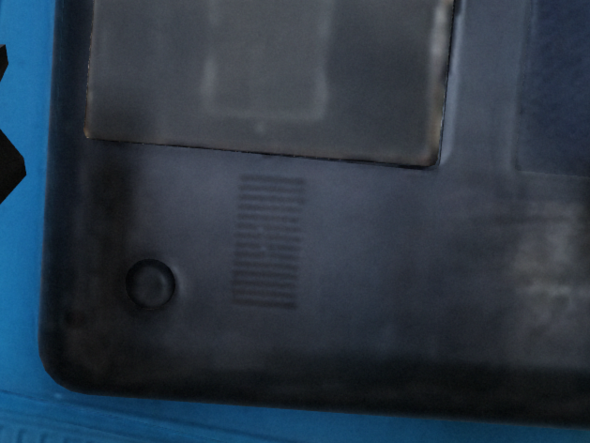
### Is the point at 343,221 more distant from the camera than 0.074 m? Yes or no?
Yes

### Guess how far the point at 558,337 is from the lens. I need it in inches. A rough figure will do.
7 in

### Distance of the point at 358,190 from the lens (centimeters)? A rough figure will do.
18 cm

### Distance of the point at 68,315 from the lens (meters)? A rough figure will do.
0.18 m

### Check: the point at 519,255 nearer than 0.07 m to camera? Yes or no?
No

